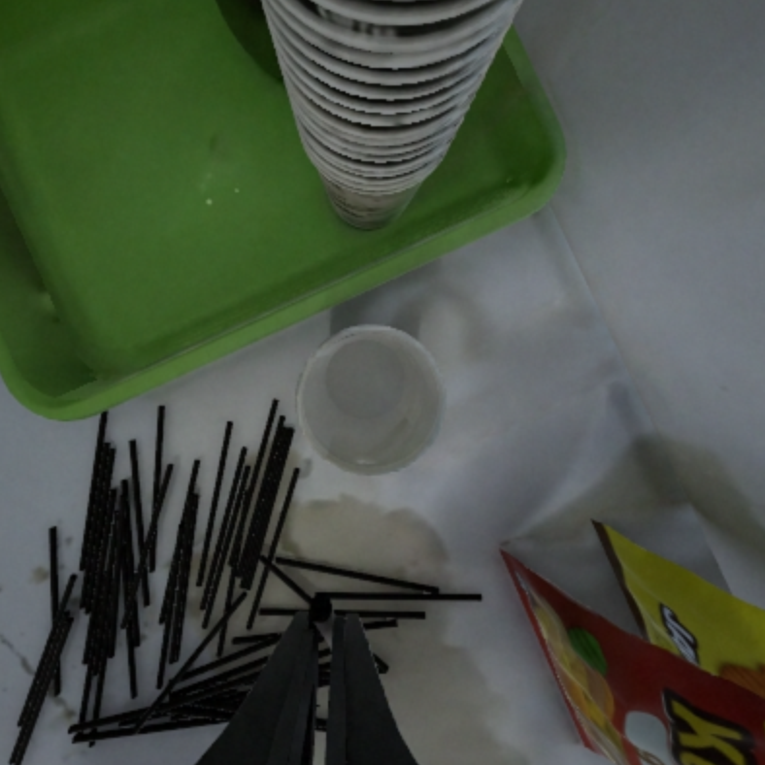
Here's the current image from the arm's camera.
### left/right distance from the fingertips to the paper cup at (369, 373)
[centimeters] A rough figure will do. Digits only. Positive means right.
2

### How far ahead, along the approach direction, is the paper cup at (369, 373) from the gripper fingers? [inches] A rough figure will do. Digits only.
7

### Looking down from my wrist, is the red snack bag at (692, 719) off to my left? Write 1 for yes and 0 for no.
0

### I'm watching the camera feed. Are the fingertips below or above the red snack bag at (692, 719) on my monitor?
above

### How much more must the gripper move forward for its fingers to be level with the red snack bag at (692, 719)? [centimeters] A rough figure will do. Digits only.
5

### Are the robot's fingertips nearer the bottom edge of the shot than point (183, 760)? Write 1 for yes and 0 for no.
0

